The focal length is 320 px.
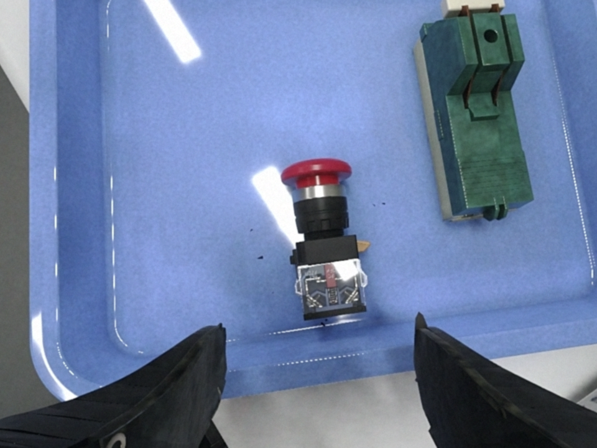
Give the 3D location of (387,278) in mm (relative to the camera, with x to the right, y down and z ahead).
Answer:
(53, 32, 183)

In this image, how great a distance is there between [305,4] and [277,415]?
24.8cm

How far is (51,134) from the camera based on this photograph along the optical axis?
16.8 centimetres

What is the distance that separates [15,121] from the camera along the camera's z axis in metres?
1.045

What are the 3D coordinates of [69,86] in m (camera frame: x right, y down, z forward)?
(-0.115, -0.070, 0.179)

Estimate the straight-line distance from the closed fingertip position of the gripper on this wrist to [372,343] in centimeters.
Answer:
5.2

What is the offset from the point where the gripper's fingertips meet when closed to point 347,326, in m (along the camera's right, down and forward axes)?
(0.018, 0.015, 0.064)

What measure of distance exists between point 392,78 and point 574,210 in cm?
14.2

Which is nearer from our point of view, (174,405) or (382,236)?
(174,405)

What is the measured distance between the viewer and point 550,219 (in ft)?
0.606

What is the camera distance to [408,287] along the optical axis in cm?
18.2

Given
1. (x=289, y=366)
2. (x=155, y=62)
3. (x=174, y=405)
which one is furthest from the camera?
(x=155, y=62)

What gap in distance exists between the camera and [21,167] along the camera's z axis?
1.027 meters

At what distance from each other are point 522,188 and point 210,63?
19.3 cm

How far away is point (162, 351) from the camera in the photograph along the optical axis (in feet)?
0.594

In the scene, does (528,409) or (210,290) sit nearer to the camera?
(528,409)

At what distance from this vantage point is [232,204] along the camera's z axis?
19.1cm

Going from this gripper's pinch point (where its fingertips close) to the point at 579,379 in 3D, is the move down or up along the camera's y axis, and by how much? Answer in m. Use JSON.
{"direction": "down", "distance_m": 0.051}

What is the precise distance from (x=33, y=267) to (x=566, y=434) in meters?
0.198

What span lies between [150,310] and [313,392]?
100 mm

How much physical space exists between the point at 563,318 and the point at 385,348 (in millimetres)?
98

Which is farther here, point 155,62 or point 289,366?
point 155,62

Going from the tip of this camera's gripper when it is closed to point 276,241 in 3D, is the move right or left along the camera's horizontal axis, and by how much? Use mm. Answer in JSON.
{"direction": "left", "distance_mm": 22}

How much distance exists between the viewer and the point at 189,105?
0.199 meters

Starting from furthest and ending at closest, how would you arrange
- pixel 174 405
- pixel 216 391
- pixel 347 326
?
pixel 347 326
pixel 216 391
pixel 174 405

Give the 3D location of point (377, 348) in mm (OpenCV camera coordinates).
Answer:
(39, 60, 151)

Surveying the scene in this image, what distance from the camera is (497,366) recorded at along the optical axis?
72mm
